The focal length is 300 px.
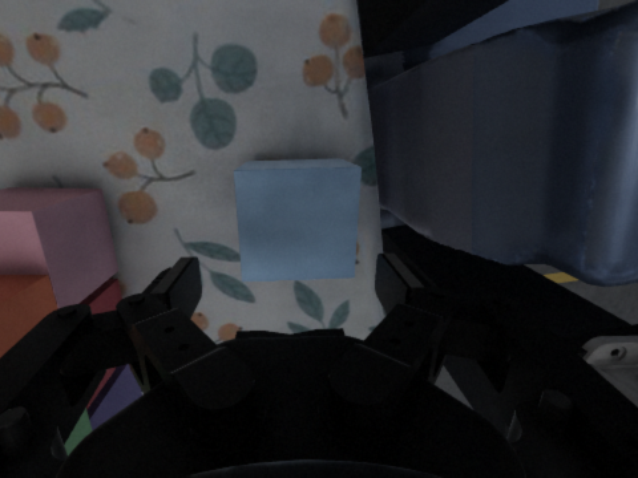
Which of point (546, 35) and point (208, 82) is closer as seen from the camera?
point (208, 82)

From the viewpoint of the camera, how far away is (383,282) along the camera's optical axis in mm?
140

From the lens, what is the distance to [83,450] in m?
0.051

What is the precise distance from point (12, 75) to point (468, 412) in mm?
307

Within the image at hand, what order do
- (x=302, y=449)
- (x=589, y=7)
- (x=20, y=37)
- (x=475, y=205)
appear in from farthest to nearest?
(x=589, y=7), (x=475, y=205), (x=20, y=37), (x=302, y=449)

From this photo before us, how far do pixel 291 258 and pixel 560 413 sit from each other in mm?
138

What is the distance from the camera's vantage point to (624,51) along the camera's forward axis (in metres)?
0.219

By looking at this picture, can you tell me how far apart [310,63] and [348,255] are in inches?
5.31

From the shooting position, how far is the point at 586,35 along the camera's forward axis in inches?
9.44

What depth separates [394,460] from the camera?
5.3 centimetres

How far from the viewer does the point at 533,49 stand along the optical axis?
0.909 feet

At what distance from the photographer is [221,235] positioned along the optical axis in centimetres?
24.5

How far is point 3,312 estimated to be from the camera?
0.140m

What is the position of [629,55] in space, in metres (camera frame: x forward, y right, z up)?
(0.218, 0.204, 0.122)

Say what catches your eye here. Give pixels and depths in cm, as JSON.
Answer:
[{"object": "blue cube", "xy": [277, 240], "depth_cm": 17.9}]

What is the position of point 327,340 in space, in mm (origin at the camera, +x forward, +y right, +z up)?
(83, 2, -28)

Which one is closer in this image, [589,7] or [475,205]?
[475,205]

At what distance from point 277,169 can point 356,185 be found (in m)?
0.045
